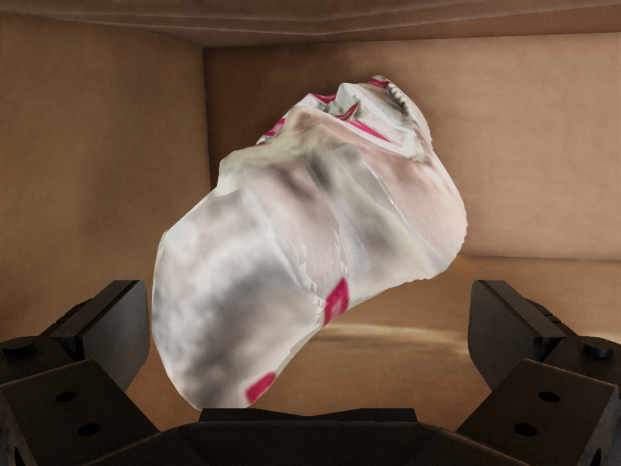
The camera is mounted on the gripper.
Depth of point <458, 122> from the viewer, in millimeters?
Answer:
About 240 mm
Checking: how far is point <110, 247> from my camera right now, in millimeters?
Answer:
About 173 mm
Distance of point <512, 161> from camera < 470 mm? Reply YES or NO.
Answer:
YES
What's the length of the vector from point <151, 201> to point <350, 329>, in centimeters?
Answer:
About 9.3 cm
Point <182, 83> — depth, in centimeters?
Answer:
About 23.3 cm
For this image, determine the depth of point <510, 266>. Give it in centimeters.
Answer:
About 24.1 cm
